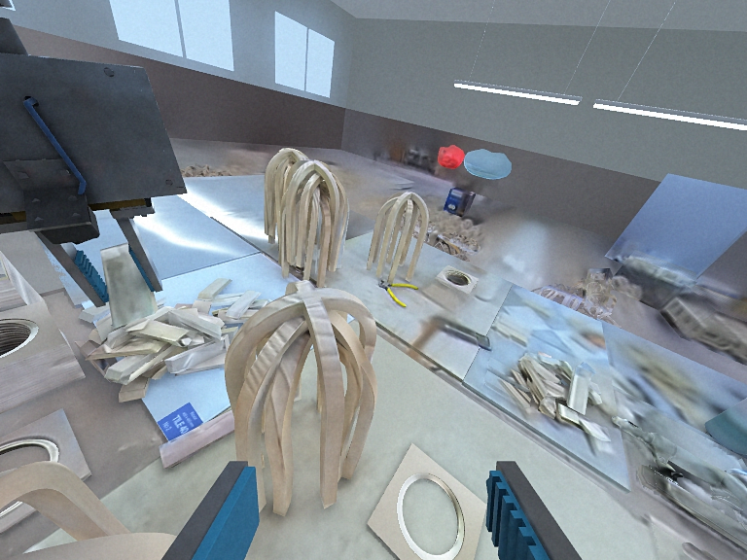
Exercise: find the lateral displacement from the fingertips to the curved wooden strips near (280, 459). (Unit: millimeters) Use a full sentence. The horizontal offset in the image from the tool tip to the curved wooden strips near (280, 459) is 84 mm left.
In the end effector's frame, what displacement reaches point (57, 225) (millimeters)? Use a full sentence. For the tool tip to get to point (57, 225), move it 196 mm left, 92 mm up and 90 mm forward.
How far is point (131, 288) displaced sideways from the gripper fingers (millimeters)? Use a full sentence. Lining my fingers up with point (131, 288) takes a sideways move of 232 mm left.
To center point (47, 558) on the gripper's axis, what sideways and vertical motion is required (millimeters)? Use a full sentence. Relative to where the gripper currently aims, point (47, 558) lies 140 mm left and 54 mm down.
Distance the end effector must still advance to come level with the curved wooden strips near (280, 459) (millimeters)? Use a full sentence. Along the gripper's pointing direction, the curved wooden strips near (280, 459) lie ahead of the fingertips by 133 mm.
Should the gripper go up or down in the onboard camera view so it's aimed squarely at point (131, 288)? Use a full sentence. To aim directly at point (131, 288), the end effector must shift, in its own camera frame, up.
